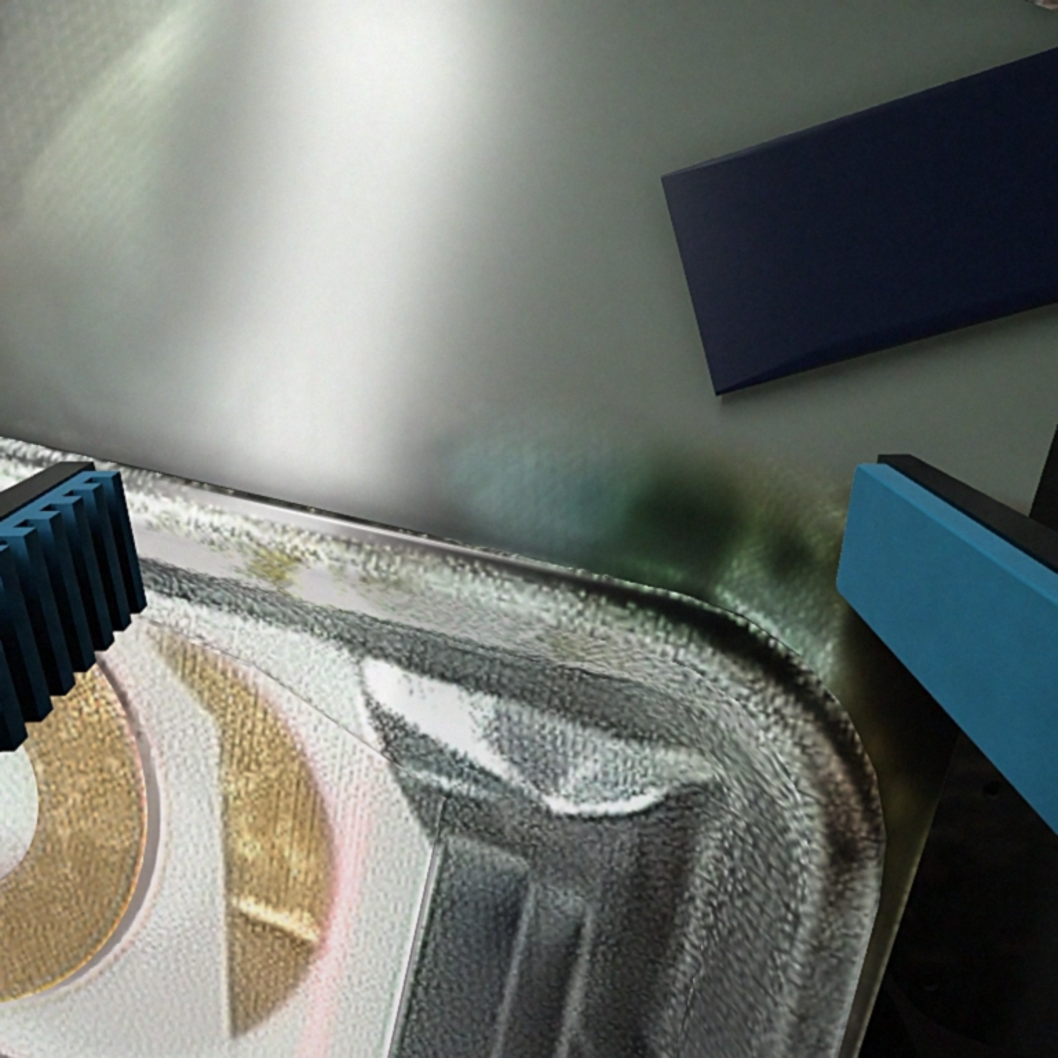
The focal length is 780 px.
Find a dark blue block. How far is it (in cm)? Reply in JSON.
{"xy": [773, 283], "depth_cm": 12.0}
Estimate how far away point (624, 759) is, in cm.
13.4
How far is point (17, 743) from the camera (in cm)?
6.5
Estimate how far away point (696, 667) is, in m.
0.113
